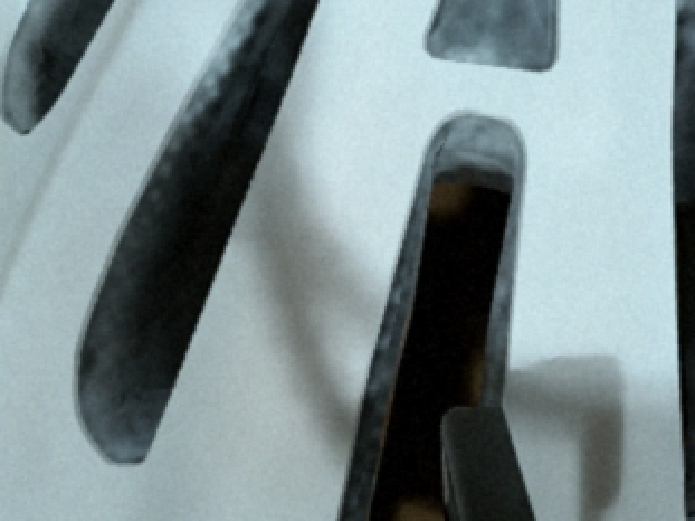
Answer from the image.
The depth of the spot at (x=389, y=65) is 0.196 meters.
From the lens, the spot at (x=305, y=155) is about 0.199 meters away.
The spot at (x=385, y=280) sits 0.199 meters from the camera.
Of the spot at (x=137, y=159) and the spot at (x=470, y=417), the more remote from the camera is the spot at (x=137, y=159).
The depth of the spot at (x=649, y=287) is 0.197 meters.
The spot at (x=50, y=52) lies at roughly 0.224 meters from the camera.
